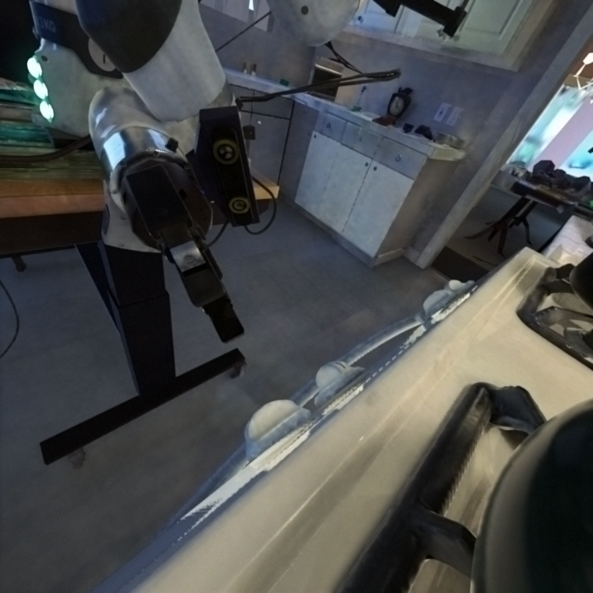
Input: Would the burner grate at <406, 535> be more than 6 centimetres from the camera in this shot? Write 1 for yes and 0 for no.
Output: 1
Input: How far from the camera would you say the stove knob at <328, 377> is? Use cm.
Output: ~24.9 centimetres
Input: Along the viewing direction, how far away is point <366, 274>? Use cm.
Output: ~207.6 centimetres
